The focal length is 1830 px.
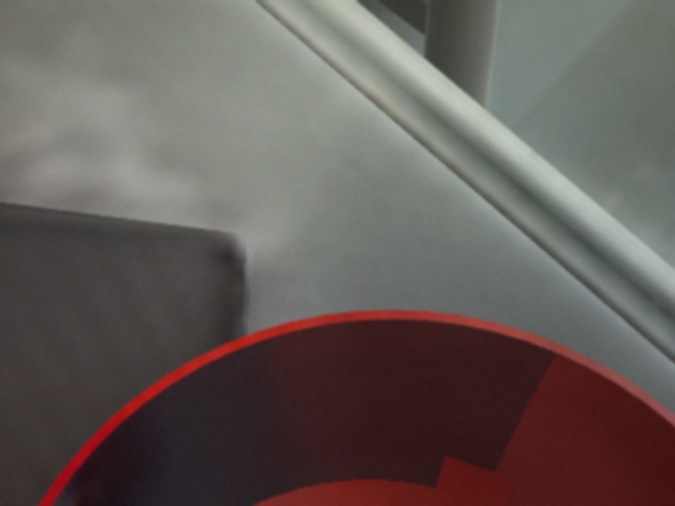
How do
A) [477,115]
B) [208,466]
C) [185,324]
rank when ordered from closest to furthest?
[208,466]
[185,324]
[477,115]

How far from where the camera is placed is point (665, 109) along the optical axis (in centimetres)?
116.6

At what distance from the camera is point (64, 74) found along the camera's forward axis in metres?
0.450

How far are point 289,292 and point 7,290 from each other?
64 mm

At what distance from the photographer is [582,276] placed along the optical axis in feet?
1.393

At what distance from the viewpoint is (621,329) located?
420 mm

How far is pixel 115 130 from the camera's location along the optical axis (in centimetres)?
44.4

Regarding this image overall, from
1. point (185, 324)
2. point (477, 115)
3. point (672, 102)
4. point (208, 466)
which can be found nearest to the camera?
point (208, 466)

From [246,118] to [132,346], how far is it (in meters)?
0.069

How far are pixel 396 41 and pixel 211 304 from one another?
0.086 meters

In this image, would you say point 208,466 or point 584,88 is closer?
point 208,466

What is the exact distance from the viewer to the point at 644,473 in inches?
14.41

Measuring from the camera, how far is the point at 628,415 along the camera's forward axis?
0.359 meters

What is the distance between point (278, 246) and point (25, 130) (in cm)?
6.9

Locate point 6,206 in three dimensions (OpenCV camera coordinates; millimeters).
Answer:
(-77, -11, 424)

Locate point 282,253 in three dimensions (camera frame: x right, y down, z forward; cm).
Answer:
(-1.3, 0.0, 42.9)

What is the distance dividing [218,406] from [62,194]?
0.098 metres

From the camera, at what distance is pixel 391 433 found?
1.248 feet

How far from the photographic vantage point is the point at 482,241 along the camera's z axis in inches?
16.92

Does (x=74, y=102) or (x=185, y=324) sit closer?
(x=185, y=324)

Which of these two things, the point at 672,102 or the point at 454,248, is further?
the point at 672,102

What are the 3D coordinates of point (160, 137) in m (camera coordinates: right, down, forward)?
(-0.043, -0.028, 0.443)

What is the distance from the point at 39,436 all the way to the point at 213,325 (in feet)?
0.149
